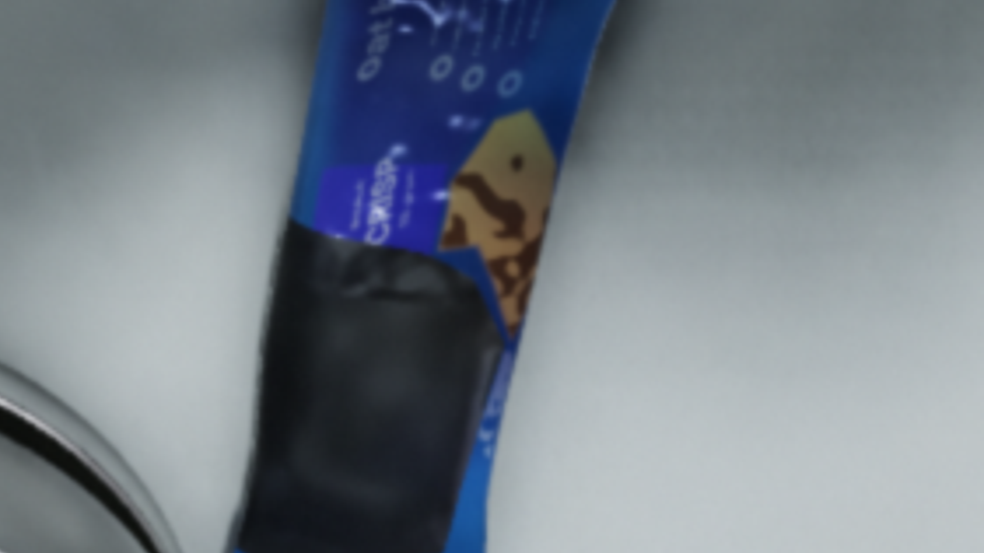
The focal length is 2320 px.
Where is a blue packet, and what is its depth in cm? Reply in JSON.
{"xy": [421, 218], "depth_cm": 39.7}
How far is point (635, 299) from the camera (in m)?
0.421
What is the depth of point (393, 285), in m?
0.402
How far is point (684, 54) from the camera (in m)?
0.402
